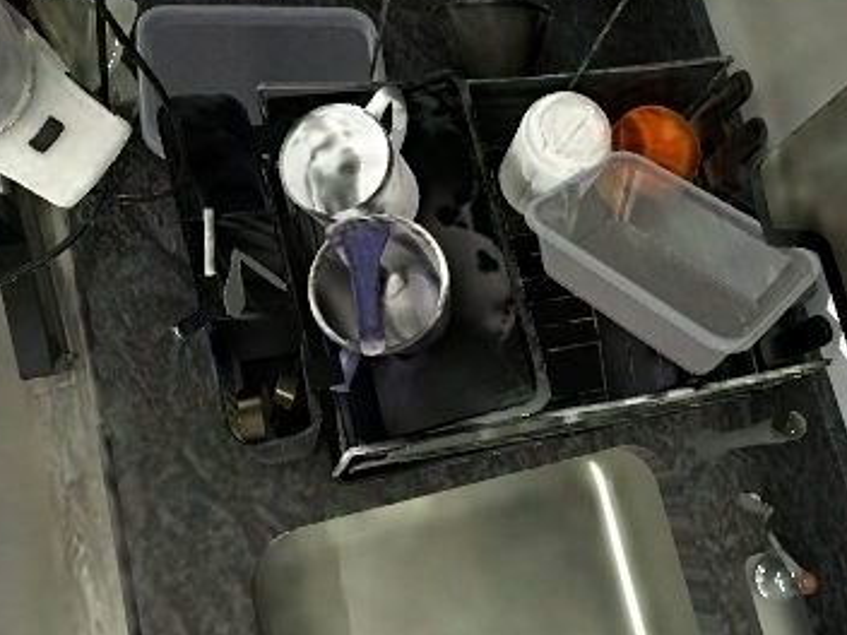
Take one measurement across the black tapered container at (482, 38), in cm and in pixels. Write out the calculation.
Actual span ≈ 9.7 cm
Edge pixels: (445, 38), (546, 38)
Span in the image = 546 - 445 = 101 px
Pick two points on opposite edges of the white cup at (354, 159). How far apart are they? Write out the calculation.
Actual span ≈ 8.3 cm
Edge pixels: (279, 170), (399, 153)
Span in the image = sqrt((399 - 279)^2 + (170 - 153)^2) = 121 px
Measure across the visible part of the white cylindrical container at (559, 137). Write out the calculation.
Actual span ≈ 10.8 cm
Edge pixels: (498, 178), (601, 110)
Span in the image = sqrt((601 - 498)^2 + (178 - 110)^2) = 123 px
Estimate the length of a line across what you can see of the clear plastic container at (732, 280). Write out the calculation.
Actual span ≈ 18.9 cm
Edge pixels: (561, 183), (769, 325)
Span in the image = sqrt((769 - 561)^2 + (325 - 183)^2) = 252 px
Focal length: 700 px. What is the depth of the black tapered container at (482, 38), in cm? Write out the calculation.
Distance = focal length * actual span / span in the image = 700 * 9.7 / 101 = 67.2 cm
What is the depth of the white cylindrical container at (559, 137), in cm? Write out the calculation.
Distance = focal length * actual span / span in the image = 700 * 10.8 / 123 = 61.5 cm
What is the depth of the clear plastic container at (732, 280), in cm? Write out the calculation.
Distance = focal length * actual span / span in the image = 700 * 18.9 / 252 = 52.5 cm
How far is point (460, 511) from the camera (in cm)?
76.7
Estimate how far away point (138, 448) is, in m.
0.576
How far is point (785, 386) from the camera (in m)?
0.663
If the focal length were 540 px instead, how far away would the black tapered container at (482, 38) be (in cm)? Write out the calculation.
Distance = focal length * actual span / span in the image = 540 * 9.7 / 101 = 51.9 cm
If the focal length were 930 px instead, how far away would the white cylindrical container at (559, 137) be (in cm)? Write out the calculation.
Distance = focal length * actual span / span in the image = 930 * 10.8 / 123 = 81.7 cm
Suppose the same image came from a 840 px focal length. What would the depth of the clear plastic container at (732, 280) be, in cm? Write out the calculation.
Distance = focal length * actual span / span in the image = 840 * 18.9 / 252 = 63.0 cm
